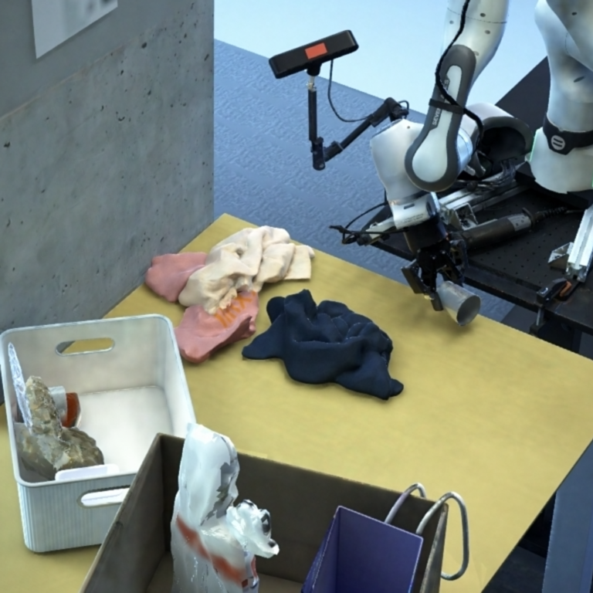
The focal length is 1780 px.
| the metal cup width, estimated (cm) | 6 |
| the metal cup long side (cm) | 9 |
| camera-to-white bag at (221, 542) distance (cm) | 248 |
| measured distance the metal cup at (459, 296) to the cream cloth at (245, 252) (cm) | 44 |
